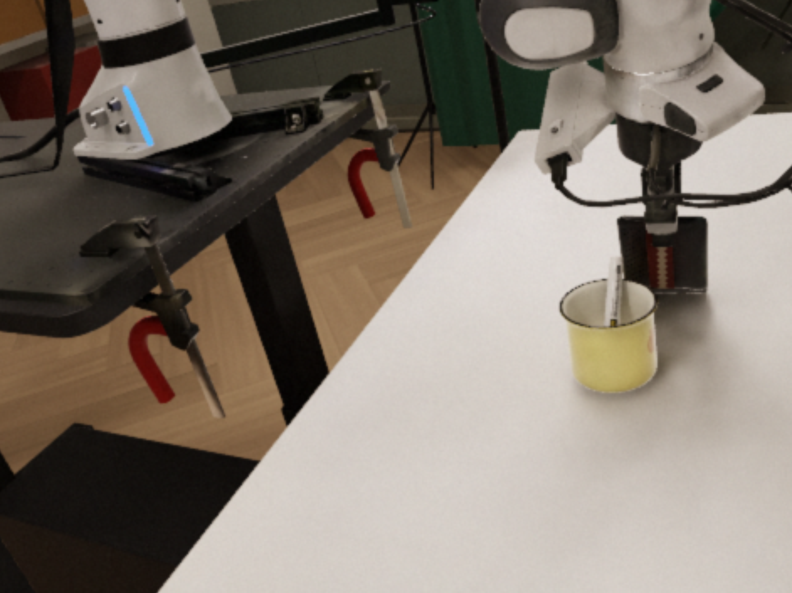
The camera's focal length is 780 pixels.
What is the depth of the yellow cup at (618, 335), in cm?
76.2
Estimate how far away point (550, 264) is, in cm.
106.7
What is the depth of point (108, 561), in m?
1.188
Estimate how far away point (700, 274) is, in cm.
82.3
